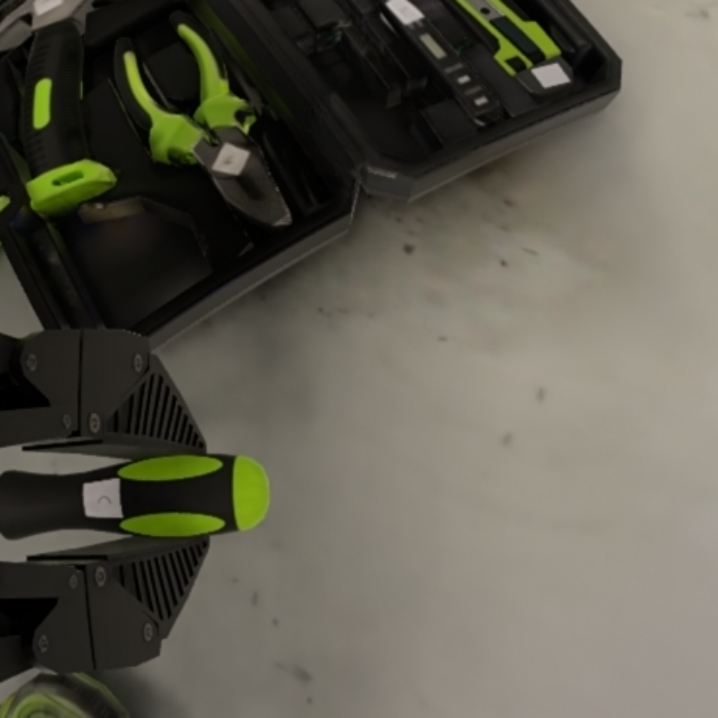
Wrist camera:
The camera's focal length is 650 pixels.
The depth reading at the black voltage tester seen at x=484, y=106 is 30 cm.
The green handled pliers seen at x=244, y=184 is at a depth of 29 cm.
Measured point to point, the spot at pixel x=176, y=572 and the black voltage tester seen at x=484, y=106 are 25 cm apart.
